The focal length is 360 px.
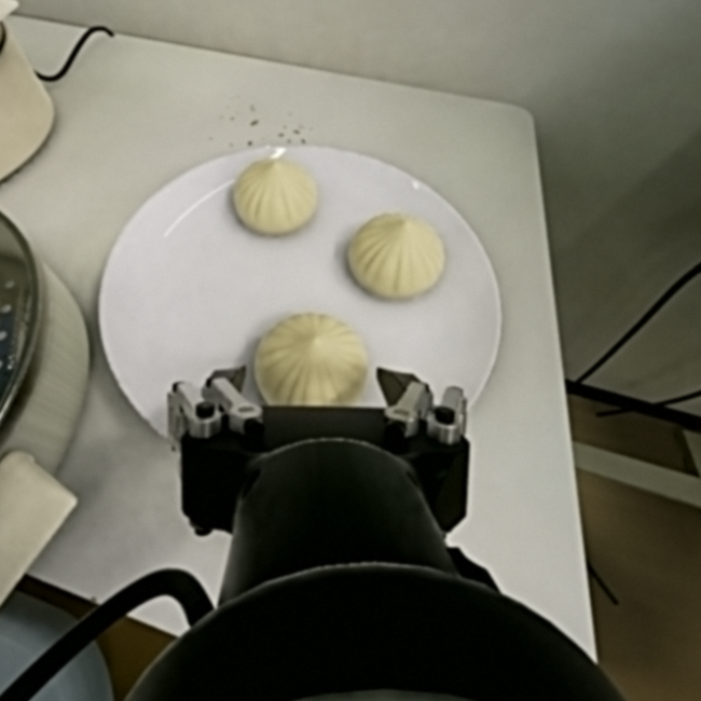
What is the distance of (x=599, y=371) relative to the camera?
1.044 metres

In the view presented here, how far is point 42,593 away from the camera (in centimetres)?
76.5

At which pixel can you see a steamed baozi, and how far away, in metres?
[307,355], 0.217 metres

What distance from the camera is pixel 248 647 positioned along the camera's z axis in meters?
0.040

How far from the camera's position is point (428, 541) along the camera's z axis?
73 millimetres

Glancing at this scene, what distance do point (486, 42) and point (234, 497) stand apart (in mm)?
549

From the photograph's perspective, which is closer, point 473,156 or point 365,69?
point 473,156

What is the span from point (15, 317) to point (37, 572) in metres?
0.177

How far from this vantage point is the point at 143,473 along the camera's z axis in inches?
9.00

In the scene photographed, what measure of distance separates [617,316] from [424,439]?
0.875 meters

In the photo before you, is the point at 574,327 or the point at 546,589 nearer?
the point at 546,589

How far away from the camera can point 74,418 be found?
0.224 meters

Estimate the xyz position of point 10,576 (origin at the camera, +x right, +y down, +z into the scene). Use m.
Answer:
(-0.158, 0.099, 0.162)

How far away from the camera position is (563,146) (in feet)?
1.667

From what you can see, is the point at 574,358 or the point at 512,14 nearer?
the point at 512,14

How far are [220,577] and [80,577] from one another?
78mm

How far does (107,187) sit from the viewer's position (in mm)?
306

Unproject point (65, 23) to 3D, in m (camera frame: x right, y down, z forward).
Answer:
(-0.454, -0.523, 0.411)
